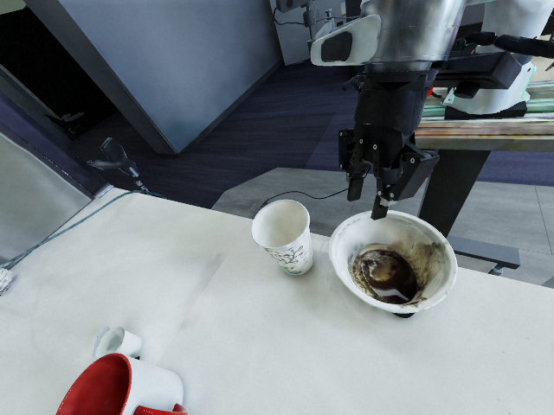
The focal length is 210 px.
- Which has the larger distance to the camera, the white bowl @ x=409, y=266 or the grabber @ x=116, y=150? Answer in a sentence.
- The grabber, it's more distant.
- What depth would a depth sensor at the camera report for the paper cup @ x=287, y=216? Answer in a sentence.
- It's about 35.5cm away.
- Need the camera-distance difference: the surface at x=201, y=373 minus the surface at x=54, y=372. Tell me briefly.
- Something like -7.2cm.
